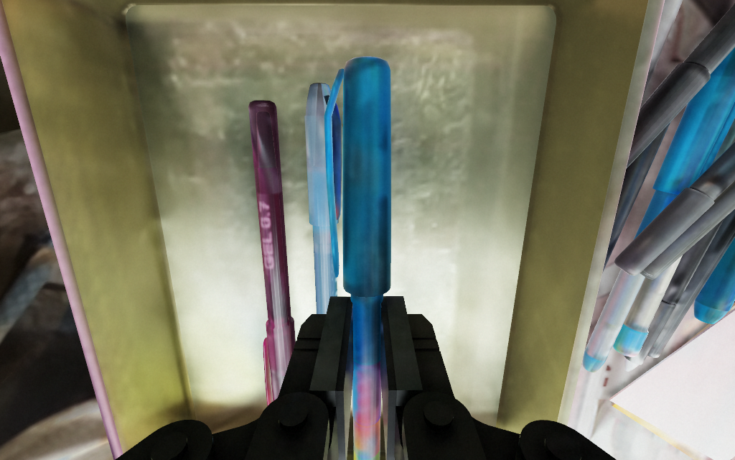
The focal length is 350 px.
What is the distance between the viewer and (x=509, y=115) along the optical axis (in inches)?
5.22

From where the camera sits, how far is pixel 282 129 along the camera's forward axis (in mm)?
136

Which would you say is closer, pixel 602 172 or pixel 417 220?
pixel 602 172

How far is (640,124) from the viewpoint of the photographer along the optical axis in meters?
0.122

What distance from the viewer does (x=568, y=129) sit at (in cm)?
11.6

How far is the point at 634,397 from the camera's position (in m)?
0.176

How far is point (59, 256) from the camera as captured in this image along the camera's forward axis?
102 millimetres

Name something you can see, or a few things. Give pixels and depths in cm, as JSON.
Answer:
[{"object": "grey capped pen", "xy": [680, 205], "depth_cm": 13.0}, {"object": "blue multicolour pen", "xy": [358, 225], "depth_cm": 8.4}, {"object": "dark grey pen", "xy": [685, 90], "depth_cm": 11.7}, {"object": "magenta pen", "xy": [270, 226], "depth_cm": 13.6}]

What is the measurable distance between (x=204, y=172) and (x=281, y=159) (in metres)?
0.032

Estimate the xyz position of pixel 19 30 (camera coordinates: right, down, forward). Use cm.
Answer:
(-9.0, -5.2, 9.0)

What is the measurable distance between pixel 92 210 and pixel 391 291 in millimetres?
115

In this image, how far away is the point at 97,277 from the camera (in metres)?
0.116

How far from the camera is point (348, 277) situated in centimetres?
9.0

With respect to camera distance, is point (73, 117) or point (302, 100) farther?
point (302, 100)

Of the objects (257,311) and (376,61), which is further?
(257,311)

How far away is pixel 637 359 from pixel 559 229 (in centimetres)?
9.5

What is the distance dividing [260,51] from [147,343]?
0.125 metres

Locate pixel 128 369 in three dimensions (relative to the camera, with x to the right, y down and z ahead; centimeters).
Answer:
(-9.1, 5.3, 13.2)
